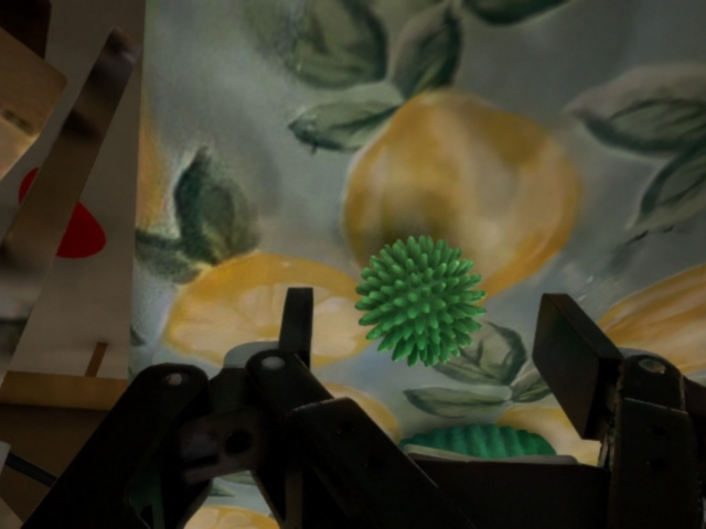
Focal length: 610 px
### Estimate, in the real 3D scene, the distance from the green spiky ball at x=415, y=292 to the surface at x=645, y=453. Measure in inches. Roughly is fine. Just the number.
3

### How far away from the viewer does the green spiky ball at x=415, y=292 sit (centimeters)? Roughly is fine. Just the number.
17

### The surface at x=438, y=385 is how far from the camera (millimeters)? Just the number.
256

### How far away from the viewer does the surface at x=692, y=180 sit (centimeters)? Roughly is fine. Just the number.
18

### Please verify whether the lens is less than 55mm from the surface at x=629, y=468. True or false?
False.

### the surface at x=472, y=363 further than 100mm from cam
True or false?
True.

